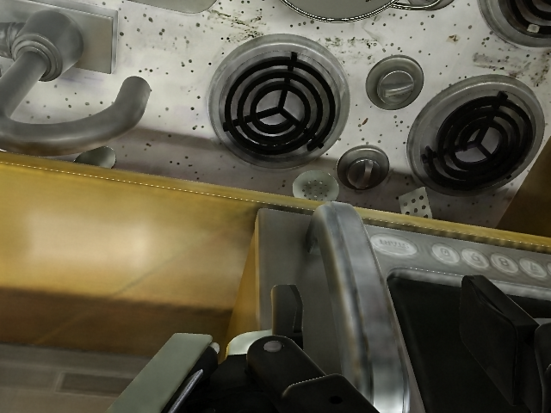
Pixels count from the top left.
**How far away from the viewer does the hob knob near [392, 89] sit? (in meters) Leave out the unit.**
0.470

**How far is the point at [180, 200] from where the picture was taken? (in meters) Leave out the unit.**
0.260

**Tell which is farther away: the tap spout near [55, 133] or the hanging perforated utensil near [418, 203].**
hanging perforated utensil

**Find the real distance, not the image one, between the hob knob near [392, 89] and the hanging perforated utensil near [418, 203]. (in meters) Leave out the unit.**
0.107

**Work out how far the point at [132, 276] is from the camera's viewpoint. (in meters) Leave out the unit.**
0.289

